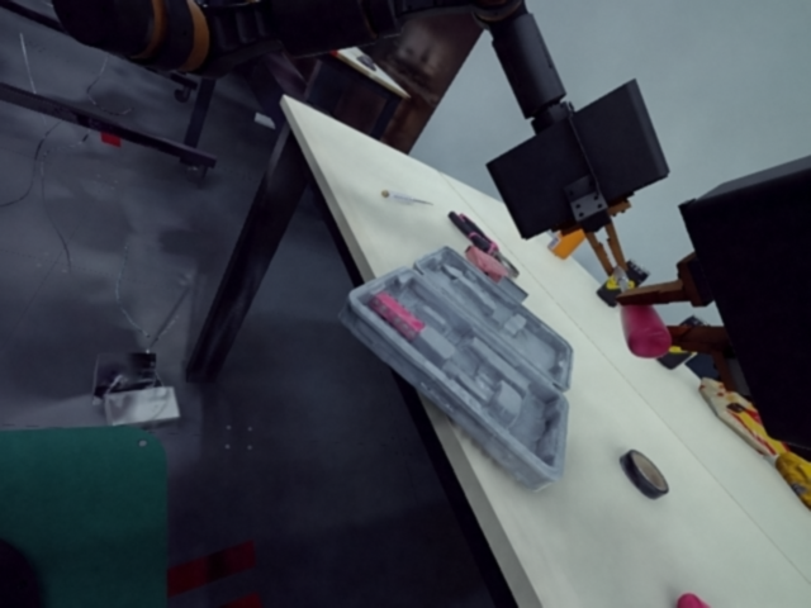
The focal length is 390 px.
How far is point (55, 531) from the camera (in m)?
0.495
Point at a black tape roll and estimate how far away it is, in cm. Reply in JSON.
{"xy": [634, 465], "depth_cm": 35.4}
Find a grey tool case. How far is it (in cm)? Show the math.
Location: (523, 361)
Edge pixels: (391, 271), (567, 426)
Size in pixels = √((567 − 391)² + (426 − 271)²) = 235 px
Physical size ≈ 19.8 cm
Depth = focal length × physical size ÷ size in pixels = 390 × 19.8 ÷ 235 = 32.9 cm
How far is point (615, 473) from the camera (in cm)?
35.0
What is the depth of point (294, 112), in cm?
65.1
